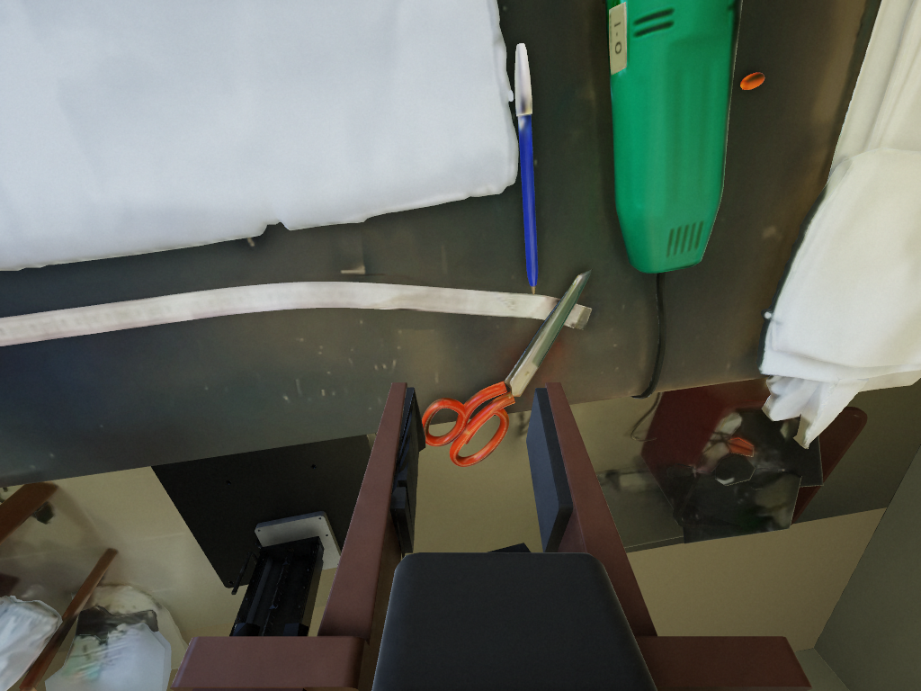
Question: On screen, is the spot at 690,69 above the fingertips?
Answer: Yes.

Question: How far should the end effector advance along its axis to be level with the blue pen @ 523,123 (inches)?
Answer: 7.6 in.

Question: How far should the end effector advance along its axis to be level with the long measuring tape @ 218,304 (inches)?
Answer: 5.7 in.

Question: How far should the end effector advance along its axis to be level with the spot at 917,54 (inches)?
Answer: 9.0 in.

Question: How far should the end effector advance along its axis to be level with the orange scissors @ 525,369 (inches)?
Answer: 5.8 in.

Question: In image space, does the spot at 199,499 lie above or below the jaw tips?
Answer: Below.

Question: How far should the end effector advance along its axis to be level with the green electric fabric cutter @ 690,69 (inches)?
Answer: 6.7 in.

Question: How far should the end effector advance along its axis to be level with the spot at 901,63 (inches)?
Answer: 9.0 in.

